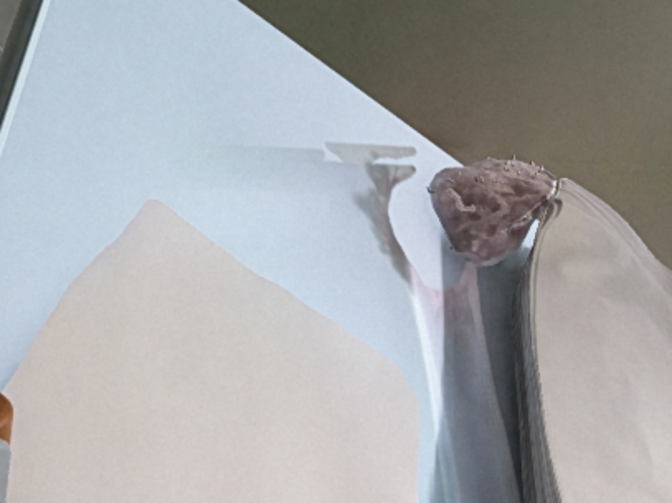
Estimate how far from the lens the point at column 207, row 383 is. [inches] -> 11.1 inches
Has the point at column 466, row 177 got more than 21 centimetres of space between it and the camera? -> Yes
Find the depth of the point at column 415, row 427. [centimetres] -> 35.7 centimetres
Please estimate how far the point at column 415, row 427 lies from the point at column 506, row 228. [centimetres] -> 14.0 centimetres
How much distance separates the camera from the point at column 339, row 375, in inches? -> 13.3 inches
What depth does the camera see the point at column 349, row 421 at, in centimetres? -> 32.7 centimetres
